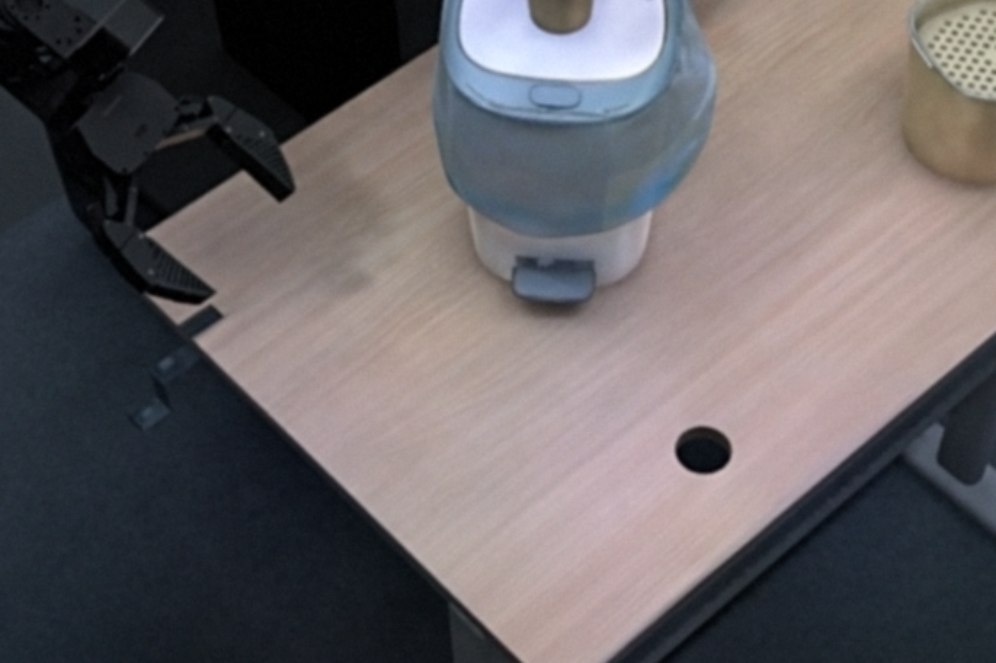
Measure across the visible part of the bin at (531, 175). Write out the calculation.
Actual size ≈ 23.5 cm
Edge pixels: (436, 134), (715, 96)
Size in the image = √((715 - 436)² + (134 - 96)²) = 282 px
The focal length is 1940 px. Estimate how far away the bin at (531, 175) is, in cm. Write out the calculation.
Depth = focal length × actual size / size in the image = 1940 × 23.5 / 282 = 161.7 cm
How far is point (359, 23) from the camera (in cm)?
226.8
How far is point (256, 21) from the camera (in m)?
2.261
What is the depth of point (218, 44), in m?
2.396
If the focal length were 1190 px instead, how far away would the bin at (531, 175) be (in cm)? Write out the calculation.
Depth = focal length × actual size / size in the image = 1190 × 23.5 / 282 = 99.2 cm
